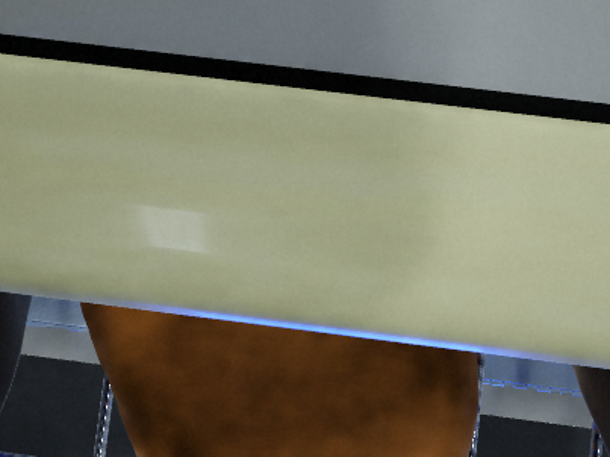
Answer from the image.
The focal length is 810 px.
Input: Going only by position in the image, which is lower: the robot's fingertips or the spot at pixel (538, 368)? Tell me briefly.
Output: In the image, the spot at pixel (538, 368) appears lower than the robot's fingertips.
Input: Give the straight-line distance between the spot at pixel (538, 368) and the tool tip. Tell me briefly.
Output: Roughly 8.2 centimetres.
